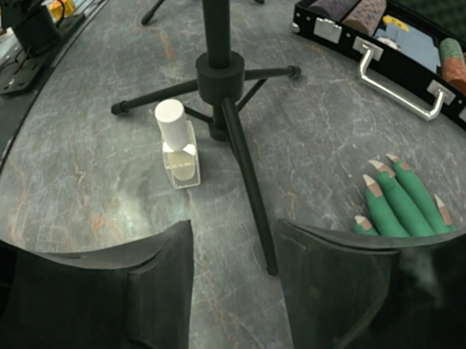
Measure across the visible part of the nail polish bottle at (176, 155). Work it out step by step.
True size ~ 2.1 cm
Edge pixels: (163, 157), (197, 152)
Size in pixels = sqrt((197 - 163)**2 + (157 - 152)**2) = 34 px
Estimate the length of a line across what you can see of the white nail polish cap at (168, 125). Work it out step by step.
True size ~ 1.5 cm
Edge pixels: (159, 127), (186, 122)
Size in pixels = sqrt((186 - 159)**2 + (127 - 122)**2) = 27 px
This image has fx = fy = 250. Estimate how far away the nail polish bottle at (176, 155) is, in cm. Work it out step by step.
Distance = focal length * true size / size in pixels = 250 * 2.1 / 34 = 15.4 cm
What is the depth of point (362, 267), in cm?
3.1
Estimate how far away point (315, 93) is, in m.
0.218
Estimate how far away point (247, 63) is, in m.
0.245
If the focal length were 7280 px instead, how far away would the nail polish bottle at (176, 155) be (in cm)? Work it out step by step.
Distance = focal length * true size / size in pixels = 7280 * 2.1 / 34 = 449.6 cm
